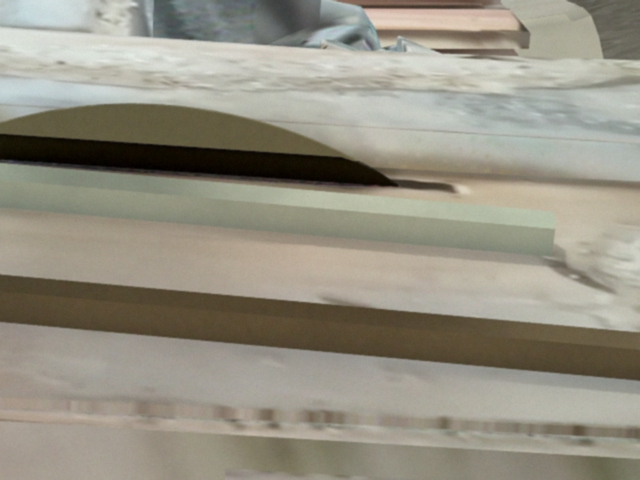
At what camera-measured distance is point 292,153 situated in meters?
0.69

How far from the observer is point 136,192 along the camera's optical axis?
25.38 inches

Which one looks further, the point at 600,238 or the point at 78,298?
the point at 600,238

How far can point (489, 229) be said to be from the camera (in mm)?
640

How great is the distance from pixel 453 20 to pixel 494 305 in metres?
0.68

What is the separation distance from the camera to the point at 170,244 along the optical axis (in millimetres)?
634

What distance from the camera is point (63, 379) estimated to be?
1.800ft

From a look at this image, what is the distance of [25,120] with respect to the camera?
26.92 inches

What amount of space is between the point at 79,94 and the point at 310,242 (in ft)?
0.39

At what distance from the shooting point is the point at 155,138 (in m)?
0.69

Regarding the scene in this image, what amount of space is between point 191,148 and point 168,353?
13.4 cm

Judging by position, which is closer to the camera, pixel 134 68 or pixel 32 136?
pixel 32 136

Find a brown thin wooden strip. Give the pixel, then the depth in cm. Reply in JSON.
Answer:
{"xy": [323, 320], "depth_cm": 56.8}

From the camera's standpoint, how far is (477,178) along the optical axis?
0.70 meters

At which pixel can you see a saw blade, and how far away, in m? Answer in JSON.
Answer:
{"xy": [172, 146], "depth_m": 0.686}

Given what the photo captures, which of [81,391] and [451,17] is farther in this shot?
[451,17]

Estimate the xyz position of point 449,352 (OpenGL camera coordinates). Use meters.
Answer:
(0.036, -0.031, -0.569)

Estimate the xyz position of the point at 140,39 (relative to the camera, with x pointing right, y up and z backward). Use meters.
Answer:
(-0.068, 0.075, -0.774)

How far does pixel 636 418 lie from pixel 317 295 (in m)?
0.11

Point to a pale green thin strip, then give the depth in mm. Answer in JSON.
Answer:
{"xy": [355, 218], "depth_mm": 642}
